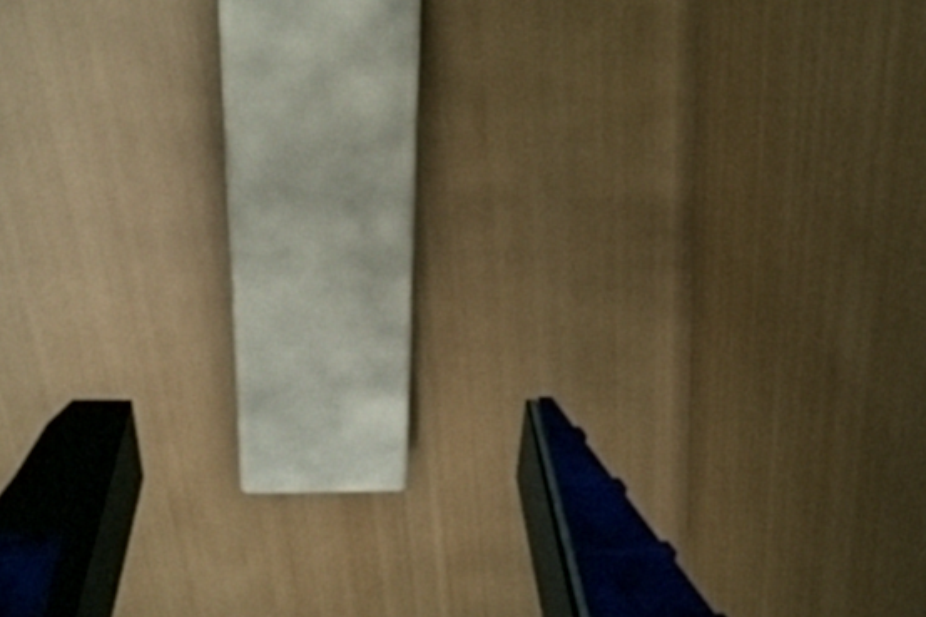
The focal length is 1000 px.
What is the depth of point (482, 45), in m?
0.16
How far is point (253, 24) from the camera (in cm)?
14.8
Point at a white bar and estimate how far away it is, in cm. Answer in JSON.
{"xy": [338, 408], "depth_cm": 17.3}
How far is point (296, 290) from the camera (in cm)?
16.4
